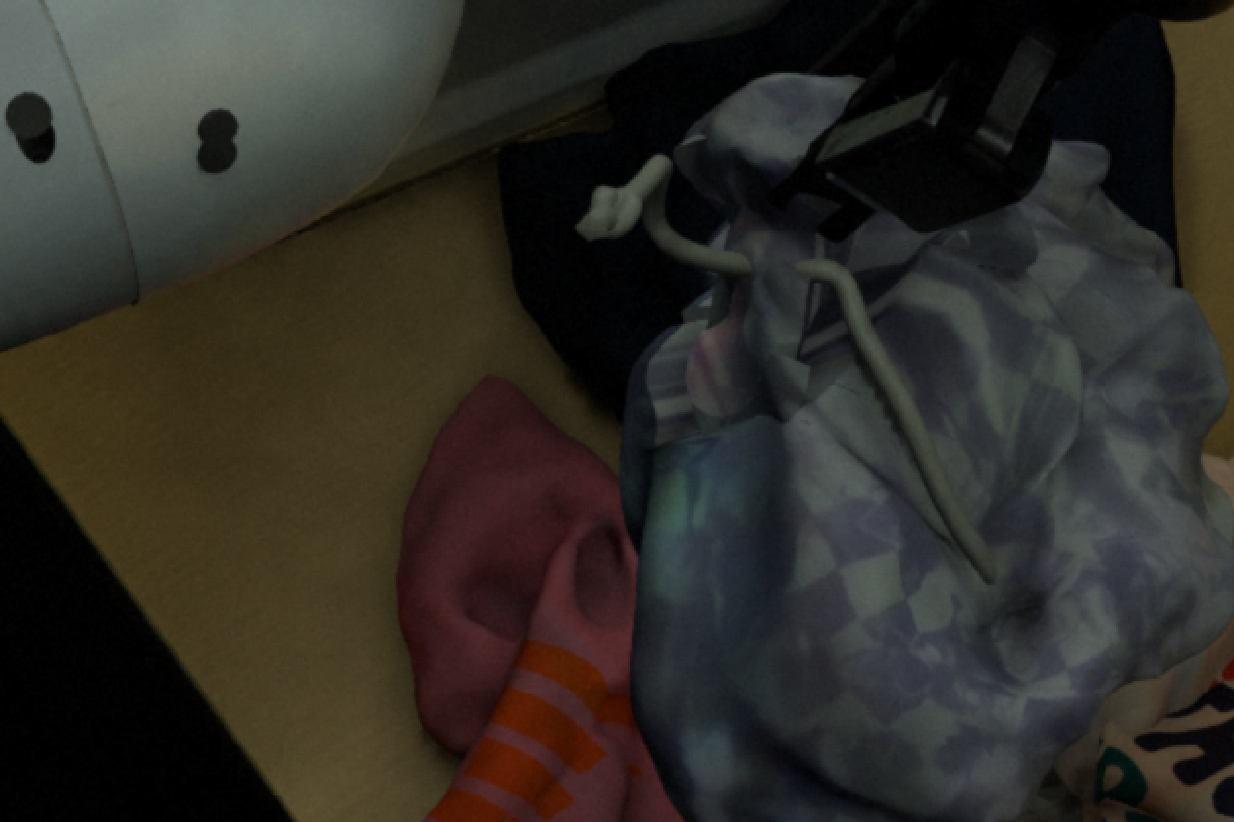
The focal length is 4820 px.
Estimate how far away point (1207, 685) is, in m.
1.448
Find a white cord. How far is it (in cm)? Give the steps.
Location: (887, 369)
Opposite edges: (816, 259), (996, 566)
Span in pixels = √((996 - 816)² + (566 - 259)²) = 356 px
Real span ≈ 9.0 cm
Depth = focal length × real span / span in pixels = 4820 × 9.0 / 356 = 121.9 cm
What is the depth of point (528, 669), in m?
1.531
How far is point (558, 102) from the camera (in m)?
1.658
